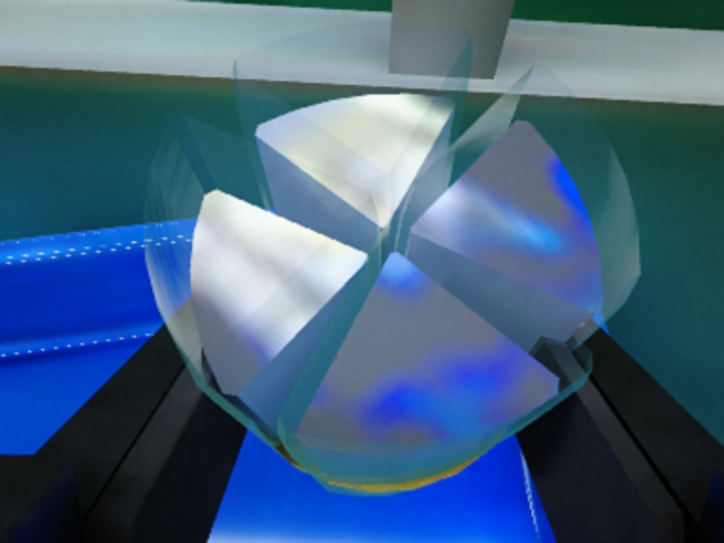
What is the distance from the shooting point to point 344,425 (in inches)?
1.87

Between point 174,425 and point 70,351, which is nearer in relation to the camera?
point 174,425

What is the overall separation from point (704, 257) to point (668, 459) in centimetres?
16.8

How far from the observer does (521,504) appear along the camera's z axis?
0.486ft

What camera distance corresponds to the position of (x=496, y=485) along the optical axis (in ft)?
0.493

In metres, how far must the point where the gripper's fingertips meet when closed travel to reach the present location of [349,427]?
0.031

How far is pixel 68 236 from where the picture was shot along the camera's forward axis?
15.0 cm

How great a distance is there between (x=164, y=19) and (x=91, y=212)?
90 mm

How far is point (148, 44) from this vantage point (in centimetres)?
22.4

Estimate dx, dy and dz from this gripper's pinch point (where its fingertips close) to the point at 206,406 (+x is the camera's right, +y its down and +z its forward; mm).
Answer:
(-17, 3, -26)

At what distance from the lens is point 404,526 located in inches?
5.75

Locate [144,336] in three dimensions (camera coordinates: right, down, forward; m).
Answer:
(-0.063, 0.019, 0.169)

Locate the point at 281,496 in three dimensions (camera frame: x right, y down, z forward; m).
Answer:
(-0.021, 0.058, 0.150)

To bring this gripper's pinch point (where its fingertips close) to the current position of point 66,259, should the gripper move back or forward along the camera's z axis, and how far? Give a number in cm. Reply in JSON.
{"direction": "forward", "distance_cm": 7.0}

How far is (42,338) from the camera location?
16.5cm

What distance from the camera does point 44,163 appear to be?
0.656 ft

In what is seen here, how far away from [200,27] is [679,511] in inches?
9.35

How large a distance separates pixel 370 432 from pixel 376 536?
4.40 inches

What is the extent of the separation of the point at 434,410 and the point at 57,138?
0.201m

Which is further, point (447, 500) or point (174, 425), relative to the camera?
point (447, 500)

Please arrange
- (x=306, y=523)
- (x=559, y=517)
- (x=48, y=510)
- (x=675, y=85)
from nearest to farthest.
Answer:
(x=48, y=510)
(x=559, y=517)
(x=306, y=523)
(x=675, y=85)

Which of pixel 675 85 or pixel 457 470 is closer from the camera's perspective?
pixel 457 470

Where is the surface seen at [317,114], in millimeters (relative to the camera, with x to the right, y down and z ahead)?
(-5, -18, 65)

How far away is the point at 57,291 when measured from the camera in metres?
0.155

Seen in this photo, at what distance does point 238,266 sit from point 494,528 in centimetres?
11.9

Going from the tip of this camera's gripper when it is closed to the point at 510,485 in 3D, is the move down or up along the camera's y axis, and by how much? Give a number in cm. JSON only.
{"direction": "down", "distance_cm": 4.7}

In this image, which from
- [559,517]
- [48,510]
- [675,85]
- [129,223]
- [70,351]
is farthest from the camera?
[675,85]
